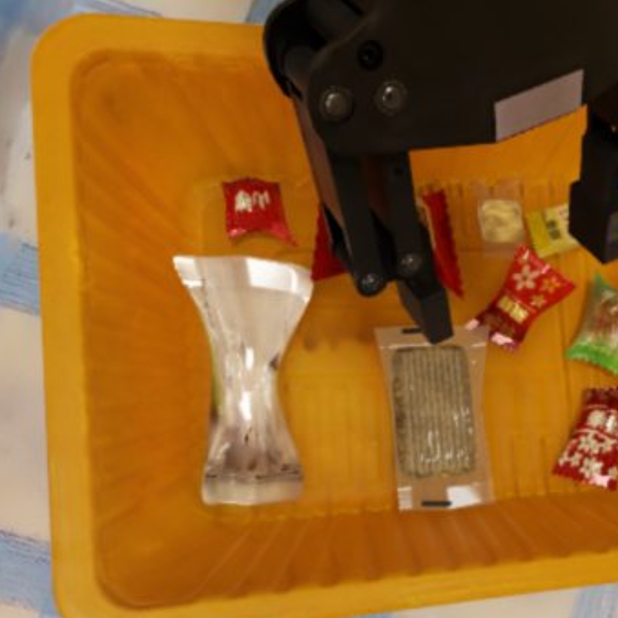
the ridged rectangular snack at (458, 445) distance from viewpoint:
26.4 centimetres.
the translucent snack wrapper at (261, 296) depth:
27.7 centimetres.
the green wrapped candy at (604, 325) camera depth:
27.6 centimetres.
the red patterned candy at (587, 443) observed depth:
26.8 centimetres.
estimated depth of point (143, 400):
25.6 centimetres.
